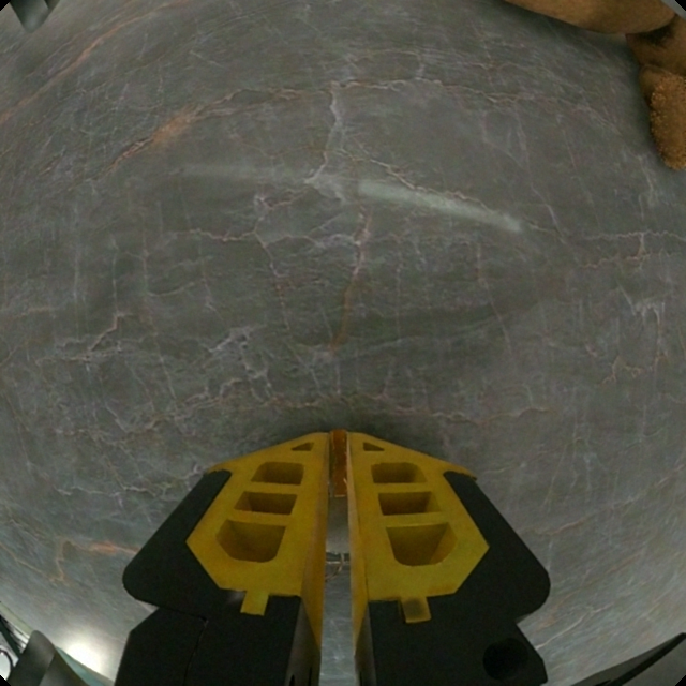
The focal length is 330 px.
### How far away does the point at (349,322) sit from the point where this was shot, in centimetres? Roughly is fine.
10 centimetres

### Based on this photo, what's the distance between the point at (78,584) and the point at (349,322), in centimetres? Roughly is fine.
20 centimetres

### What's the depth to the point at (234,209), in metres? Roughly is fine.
0.09 metres

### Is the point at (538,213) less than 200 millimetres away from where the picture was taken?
Yes

